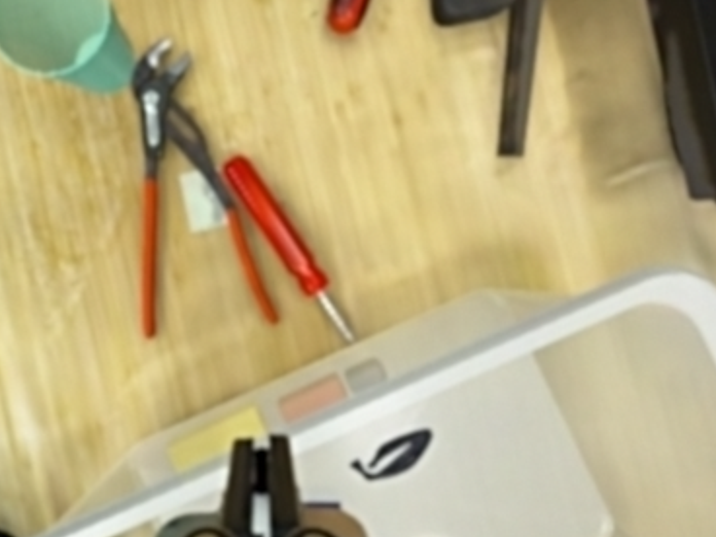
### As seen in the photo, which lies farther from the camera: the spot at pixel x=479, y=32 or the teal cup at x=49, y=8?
The spot at pixel x=479, y=32.

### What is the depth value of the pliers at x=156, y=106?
25.2cm.

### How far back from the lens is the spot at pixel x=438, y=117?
31.7cm.

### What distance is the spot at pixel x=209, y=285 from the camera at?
29.4cm.

